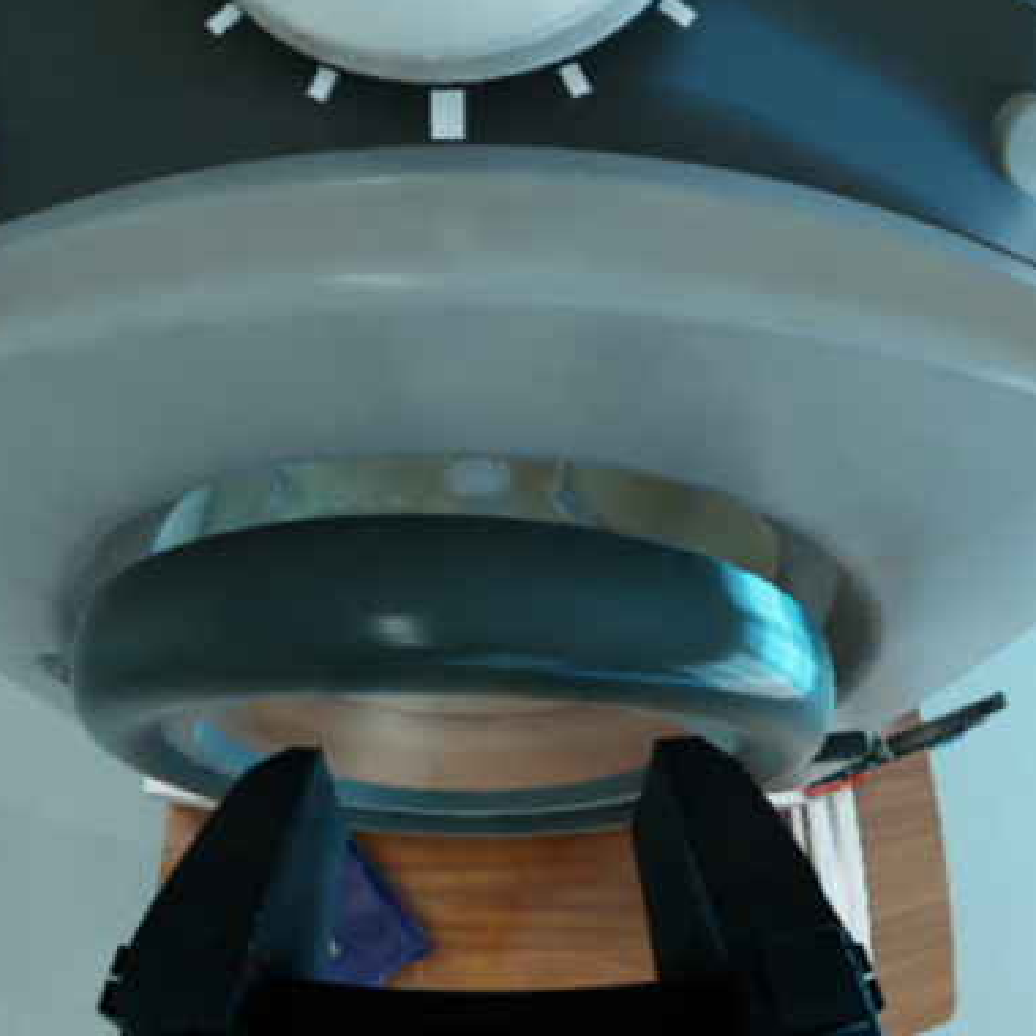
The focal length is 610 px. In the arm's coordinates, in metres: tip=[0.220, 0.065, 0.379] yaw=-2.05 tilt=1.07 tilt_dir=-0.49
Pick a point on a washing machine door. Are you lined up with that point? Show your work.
Washing machine door: pixel (475, 691)
Where the gripper would land if lowered straight down: (481, 878)
Error right in the image ≈ -0.002 m
Error up in the image ≈ 0.016 m
Image right, in the arm's axes = (cos(yaw), sin(yaw)) = (cos(-2.05), sin(-2.05)) = (-0.461, -0.887)
Image up, in the arm's axes = (-sin(yaw), cos(yaw)) = (0.887, -0.461)
Move = error right * image right + error up * image up = -0.002 * (-0.461, -0.887) + 0.016 * (0.887, -0.461) = (0.015, -0.006) m
New position = tip + move = (0.220, 0.065) + (0.015, -0.006) = (0.235, 0.059) m
Distance to move = sqrt(0.015^2 + (-0.006)^2) = 0.016 m
Lined up (within 0.02 m)? 0.016 < 0.02, so yes
